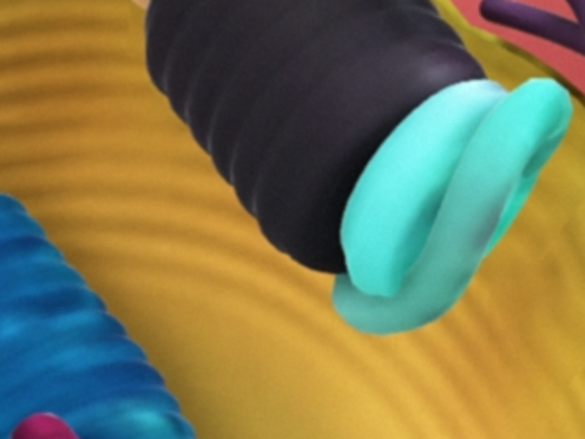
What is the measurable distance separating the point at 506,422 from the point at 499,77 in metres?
0.053

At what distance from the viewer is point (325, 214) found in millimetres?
276

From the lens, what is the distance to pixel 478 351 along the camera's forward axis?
15.37 inches

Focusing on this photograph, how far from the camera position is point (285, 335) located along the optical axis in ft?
1.309

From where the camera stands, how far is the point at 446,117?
0.268 m

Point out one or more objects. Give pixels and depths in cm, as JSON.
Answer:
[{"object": "black doll", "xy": [264, 25], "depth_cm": 27.4}]

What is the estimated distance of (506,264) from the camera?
0.383 meters

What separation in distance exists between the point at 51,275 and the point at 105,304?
0.011 metres

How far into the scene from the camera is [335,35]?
271 millimetres

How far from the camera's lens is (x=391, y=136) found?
0.270 metres

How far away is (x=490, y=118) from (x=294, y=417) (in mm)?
137

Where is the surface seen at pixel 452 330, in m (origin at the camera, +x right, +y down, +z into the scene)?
(0.023, 0.016, 0.393)

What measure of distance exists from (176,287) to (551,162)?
0.206 feet

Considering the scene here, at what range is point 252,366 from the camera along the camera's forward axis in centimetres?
39.7

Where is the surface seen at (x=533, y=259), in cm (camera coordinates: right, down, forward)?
(3.3, 0.6, 37.8)
